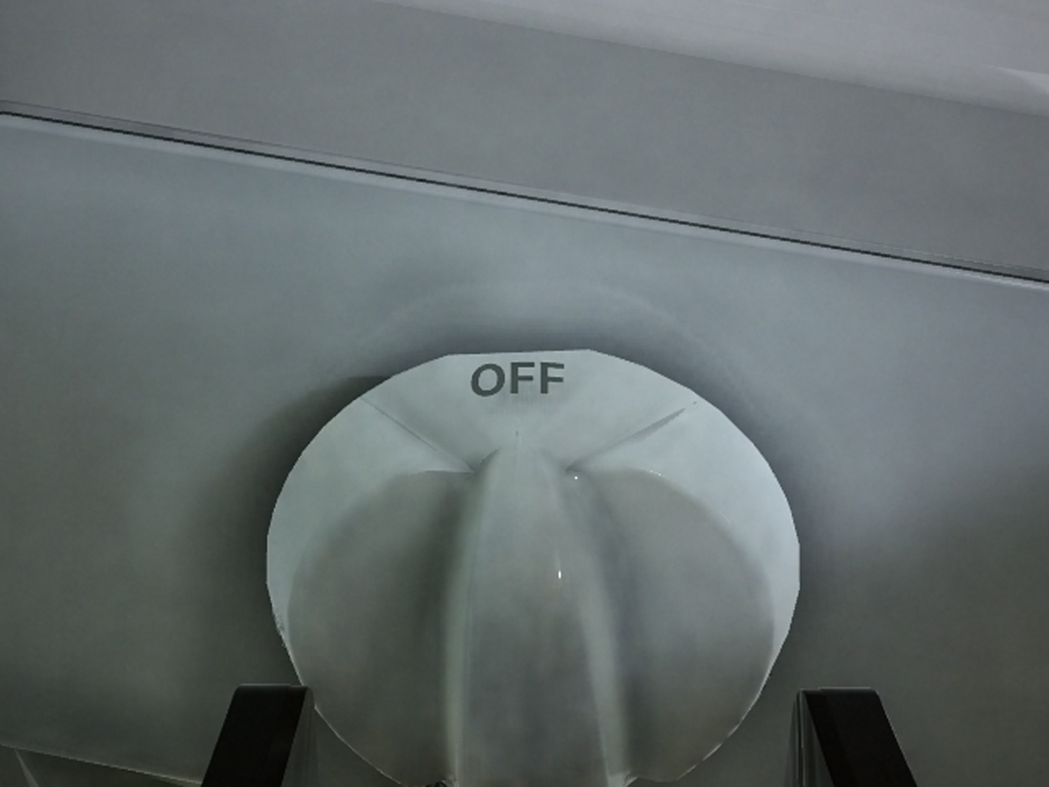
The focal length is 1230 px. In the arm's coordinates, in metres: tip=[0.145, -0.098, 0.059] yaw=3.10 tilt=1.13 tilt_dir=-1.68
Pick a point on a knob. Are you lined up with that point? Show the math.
Knob: pixel (535, 559)
Spot straight below the gripper: (547, 763)
Offset right in the picture: about -0.004 m
Offset up in the picture: about 0.013 m
Picture right, in the arm's axes = (cos(yaw), sin(yaw)) = (cos(3.10), sin(3.10)) = (-0.999, 0.042)
Picture up, in the arm's axes = (-sin(yaw), cos(yaw)) = (-0.042, -0.999)
Move = offset right * picture right + offset up * picture up = -0.004 * (-0.999, 0.042) + 0.013 * (-0.042, -0.999) = (0.003, -0.013) m
New position = tip + move = (0.145, -0.098) + (0.003, -0.013) = (0.148, -0.111) m
Distance to move = sqrt(0.003^2 + (-0.013)^2) = 0.013 m
Lined up (within 0.02 m)? 0.013 < 0.02, so yes
